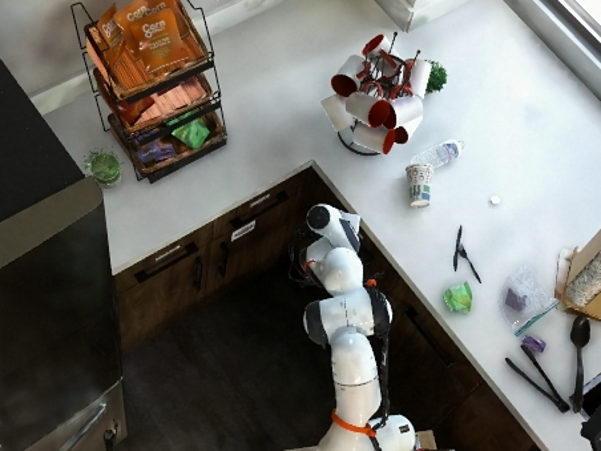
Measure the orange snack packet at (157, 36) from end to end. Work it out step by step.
True size ≈ 15.2 cm
Edges: (150, 14), (167, 66)
Size in pixels = √((167 - 150)² + (66 - 14)²) = 55 px
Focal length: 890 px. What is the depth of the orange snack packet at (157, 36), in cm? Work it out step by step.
Depth = focal length · true size / size in pixels = 890 · 15.2 / 55 = 246.0 cm
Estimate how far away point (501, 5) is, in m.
3.313
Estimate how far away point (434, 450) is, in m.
2.585
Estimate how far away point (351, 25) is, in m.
3.178
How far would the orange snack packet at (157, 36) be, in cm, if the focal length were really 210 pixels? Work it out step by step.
Depth = focal length · true size / size in pixels = 210 · 15.2 / 55 = 58.0 cm
